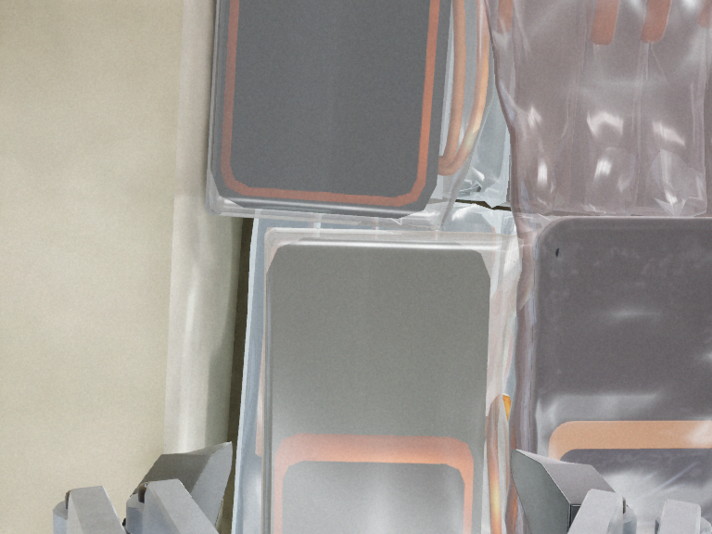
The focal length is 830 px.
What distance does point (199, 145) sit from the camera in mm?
236

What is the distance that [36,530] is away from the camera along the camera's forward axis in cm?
20.8

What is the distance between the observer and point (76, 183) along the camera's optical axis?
7.92 inches

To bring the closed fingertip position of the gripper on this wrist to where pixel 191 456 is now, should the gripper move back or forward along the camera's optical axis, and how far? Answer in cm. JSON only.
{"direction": "back", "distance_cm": 4.0}

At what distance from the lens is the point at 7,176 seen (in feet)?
0.65

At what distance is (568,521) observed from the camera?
17.0 cm

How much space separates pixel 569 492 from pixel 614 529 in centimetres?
3.3

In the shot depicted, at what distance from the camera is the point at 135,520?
15.8 cm

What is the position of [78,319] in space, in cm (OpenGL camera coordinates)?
(-6.8, -1.3, -20.5)

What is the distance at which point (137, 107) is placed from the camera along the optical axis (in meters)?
0.20

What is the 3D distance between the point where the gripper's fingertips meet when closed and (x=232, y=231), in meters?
0.11

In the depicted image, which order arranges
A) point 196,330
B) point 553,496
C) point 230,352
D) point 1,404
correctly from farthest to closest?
point 230,352
point 196,330
point 1,404
point 553,496

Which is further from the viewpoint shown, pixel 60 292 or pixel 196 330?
pixel 196 330

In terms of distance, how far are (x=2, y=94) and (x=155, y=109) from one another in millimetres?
35

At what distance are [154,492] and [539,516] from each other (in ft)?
0.31

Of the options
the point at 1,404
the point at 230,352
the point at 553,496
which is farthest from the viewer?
the point at 230,352

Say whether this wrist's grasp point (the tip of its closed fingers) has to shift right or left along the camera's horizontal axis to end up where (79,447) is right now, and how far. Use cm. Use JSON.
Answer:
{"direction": "left", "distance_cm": 7.4}

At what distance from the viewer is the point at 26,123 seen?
0.644 feet

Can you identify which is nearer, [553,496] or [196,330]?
[553,496]

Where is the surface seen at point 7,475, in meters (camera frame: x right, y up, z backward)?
(-0.085, -0.051, -0.205)

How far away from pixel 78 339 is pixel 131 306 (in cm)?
1.5

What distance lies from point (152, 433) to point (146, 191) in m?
0.06

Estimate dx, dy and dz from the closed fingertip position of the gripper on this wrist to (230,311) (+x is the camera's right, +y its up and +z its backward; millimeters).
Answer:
(-53, 34, -91)

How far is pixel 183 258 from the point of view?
22.4 cm

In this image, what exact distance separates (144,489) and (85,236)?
0.233ft

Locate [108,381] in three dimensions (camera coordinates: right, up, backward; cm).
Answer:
(-6.2, -2.9, -20.9)

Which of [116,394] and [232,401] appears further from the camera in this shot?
[232,401]
